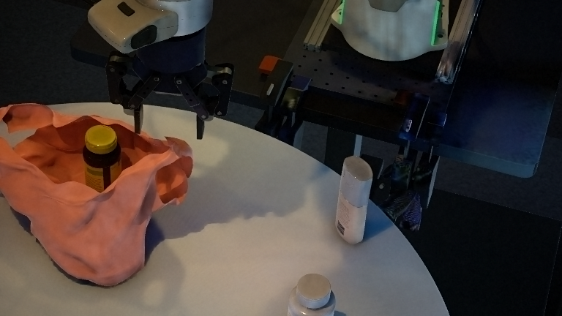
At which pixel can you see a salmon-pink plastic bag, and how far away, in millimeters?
[105, 241], 1460 millimeters

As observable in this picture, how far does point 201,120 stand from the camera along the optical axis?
1.361 metres

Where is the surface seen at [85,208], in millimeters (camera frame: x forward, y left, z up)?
(1440, 237, -62)

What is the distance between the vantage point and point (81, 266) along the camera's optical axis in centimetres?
146.8

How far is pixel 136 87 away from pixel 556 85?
0.758 meters

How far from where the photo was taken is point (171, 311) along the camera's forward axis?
146.6cm

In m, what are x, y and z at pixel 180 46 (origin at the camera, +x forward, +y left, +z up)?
(1.254, 0.106, 0.118)

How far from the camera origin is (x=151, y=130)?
1688mm

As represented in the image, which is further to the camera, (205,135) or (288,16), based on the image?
(288,16)

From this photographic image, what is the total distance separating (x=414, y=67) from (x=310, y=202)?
33.2cm

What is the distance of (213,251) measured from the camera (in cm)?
153.7

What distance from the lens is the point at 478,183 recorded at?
3.157 metres

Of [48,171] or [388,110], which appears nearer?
[48,171]

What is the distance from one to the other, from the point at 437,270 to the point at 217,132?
3.533ft

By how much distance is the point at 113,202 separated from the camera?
1.456 m

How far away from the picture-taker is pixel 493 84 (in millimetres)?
1828

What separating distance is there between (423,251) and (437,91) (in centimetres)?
93.9

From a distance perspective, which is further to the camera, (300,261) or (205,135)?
(205,135)

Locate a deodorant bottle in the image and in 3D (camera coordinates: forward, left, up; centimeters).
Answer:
[350,214], at (152.2, -8.9, -7.3)
